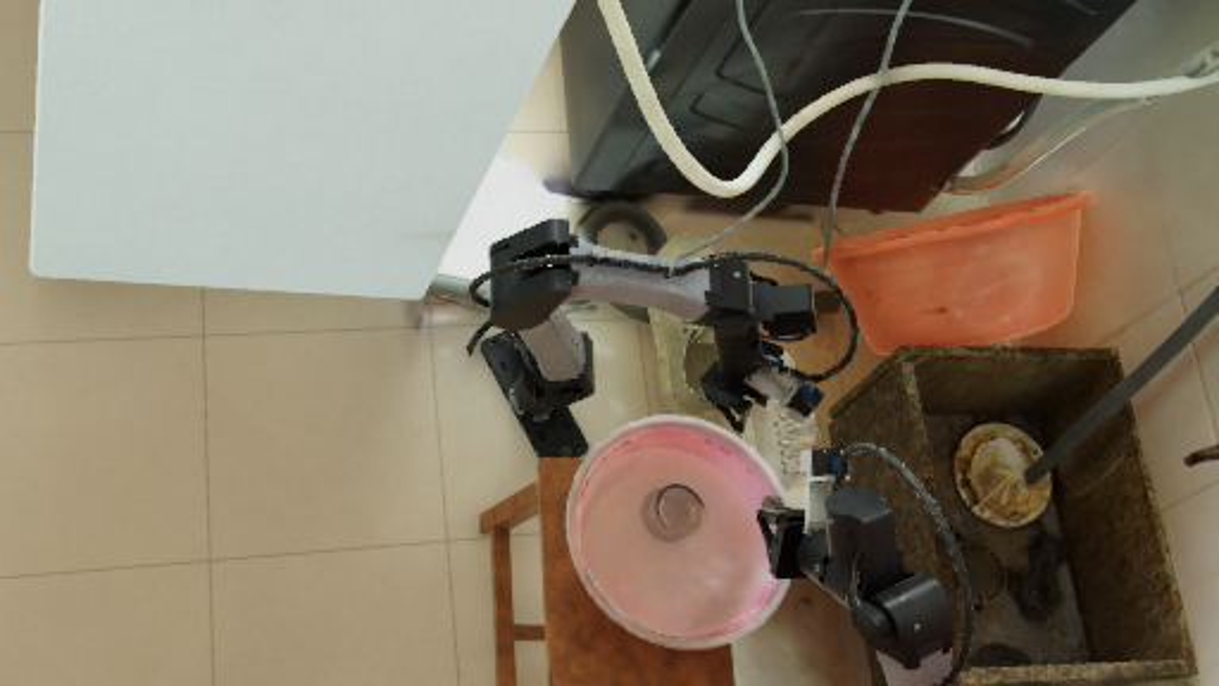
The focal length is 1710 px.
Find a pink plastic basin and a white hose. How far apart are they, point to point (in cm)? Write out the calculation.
Pink plastic basin: pixel (644, 589), depth ≈ 191.1 cm
White hose: pixel (1098, 89), depth ≈ 194.4 cm
Offset across the image ≈ 76.5 cm
Depth offset = 194.4 - 191.1 = 3.3 cm
Straight-line distance = √(offset across the image² + depth offset²) = √(76.5² + 3.3²) = 76.6 cm
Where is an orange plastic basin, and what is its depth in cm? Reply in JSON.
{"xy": [896, 296], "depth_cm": 229.1}
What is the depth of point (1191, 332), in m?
2.139
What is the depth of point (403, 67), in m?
1.775
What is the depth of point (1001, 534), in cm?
242.5
